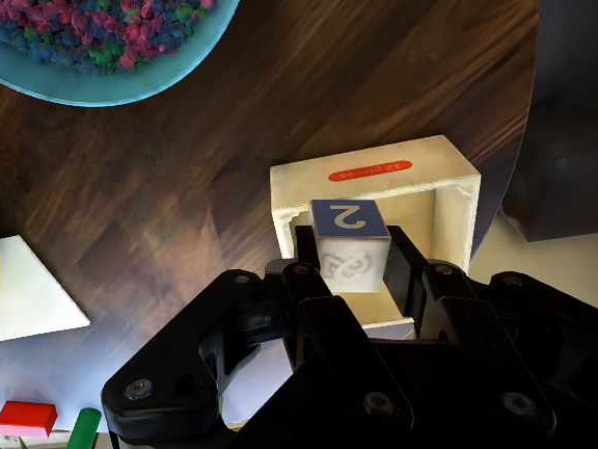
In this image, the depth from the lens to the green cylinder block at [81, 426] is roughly 464 mm.
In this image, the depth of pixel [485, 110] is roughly 290 mm.
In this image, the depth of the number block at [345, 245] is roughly 155 mm.
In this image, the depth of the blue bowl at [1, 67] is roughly 188 mm.
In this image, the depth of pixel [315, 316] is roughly 96 mm.
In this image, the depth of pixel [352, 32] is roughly 251 mm.
